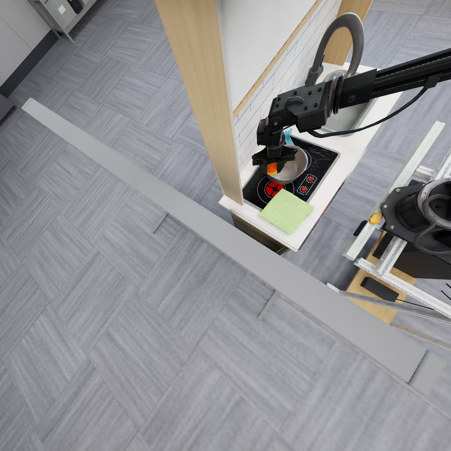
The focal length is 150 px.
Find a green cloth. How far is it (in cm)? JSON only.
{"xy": [288, 211], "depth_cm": 45.0}
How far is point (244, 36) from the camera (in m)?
0.167
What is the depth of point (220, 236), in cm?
24.6
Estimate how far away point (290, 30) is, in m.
0.224
